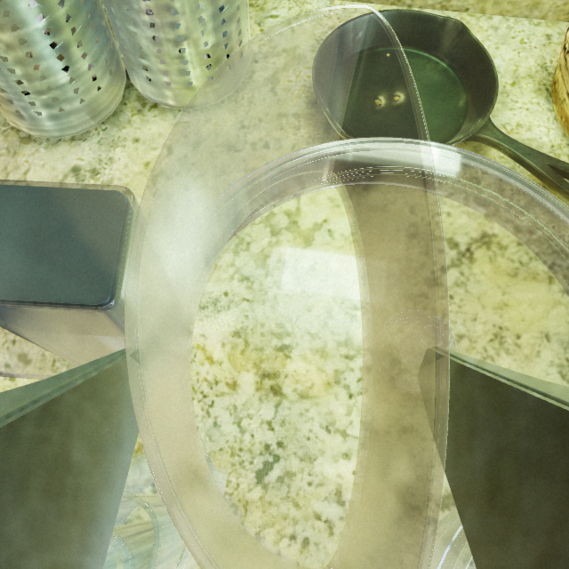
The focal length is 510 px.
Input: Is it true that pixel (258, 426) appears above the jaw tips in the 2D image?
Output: No.
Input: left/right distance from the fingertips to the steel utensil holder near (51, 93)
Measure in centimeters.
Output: Around 17.5 cm left.
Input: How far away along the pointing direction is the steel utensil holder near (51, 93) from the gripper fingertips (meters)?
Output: 0.327 m from the fingertips.
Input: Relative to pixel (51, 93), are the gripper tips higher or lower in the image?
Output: In the image, the gripper tips appear lower than pixel (51, 93).
